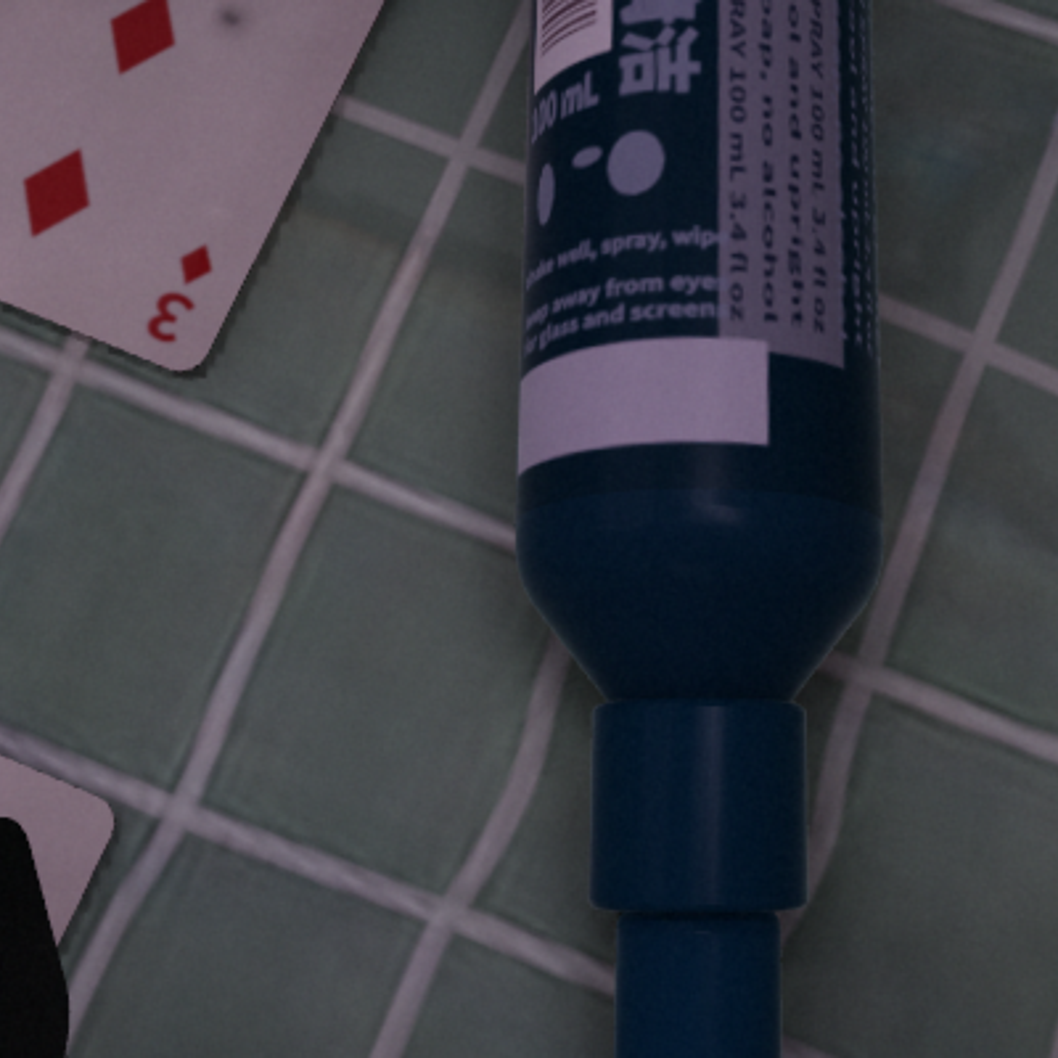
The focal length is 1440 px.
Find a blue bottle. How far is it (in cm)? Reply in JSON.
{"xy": [718, 212], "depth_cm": 15.2}
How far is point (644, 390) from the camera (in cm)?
14.8
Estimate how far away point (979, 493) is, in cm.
19.0
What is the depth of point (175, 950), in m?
0.179
